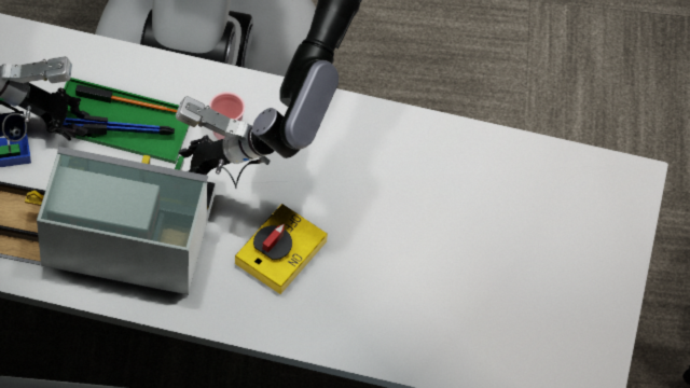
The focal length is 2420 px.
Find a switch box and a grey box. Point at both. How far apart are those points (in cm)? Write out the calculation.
Switch box: at (264, 258), depth ≈ 446.0 cm
Grey box: at (154, 243), depth ≈ 430.8 cm
Offset across the image ≈ 19.3 cm
Depth offset = 446.0 - 430.8 = 15.2 cm
Straight-line distance = √(offset across the image² + depth offset²) = √(19.3² + 15.2²) = 24.6 cm
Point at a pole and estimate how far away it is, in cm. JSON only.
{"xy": [81, 88], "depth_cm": 464.1}
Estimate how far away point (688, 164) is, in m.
5.561
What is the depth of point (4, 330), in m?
5.230
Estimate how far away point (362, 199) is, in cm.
457.5
